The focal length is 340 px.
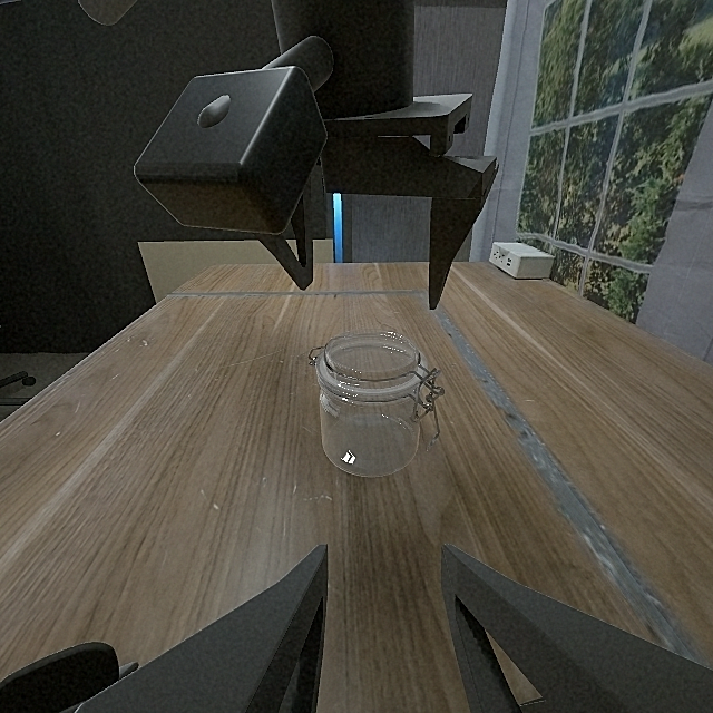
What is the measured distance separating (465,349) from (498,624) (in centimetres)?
38.3

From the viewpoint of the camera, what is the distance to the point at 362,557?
0.660ft

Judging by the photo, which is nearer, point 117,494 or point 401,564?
point 401,564

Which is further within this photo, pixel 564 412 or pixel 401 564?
pixel 564 412

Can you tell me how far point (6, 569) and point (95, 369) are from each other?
242 millimetres

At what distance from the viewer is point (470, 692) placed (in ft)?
0.265

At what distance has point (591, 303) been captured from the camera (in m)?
0.569

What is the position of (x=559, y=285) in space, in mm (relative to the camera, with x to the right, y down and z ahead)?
(390, -136, 653)

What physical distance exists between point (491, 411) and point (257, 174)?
11.69 inches

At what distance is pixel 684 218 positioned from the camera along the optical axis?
16.32 inches

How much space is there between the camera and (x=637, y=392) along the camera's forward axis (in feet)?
1.135

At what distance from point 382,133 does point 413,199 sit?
6.262 ft

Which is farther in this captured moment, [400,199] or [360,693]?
[400,199]

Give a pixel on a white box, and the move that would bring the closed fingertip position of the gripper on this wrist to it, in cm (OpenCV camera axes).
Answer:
(536, 266), offset (34.7, -24.2, 56.6)

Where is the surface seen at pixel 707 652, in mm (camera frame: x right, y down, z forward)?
(167, 141, 162)

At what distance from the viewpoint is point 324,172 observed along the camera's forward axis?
151mm

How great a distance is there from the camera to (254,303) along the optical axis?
1.881 ft

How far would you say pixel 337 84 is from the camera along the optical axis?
0.133 m

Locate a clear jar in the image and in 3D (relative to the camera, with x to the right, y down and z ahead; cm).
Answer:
(357, 371), at (0.0, 0.9, 21.4)
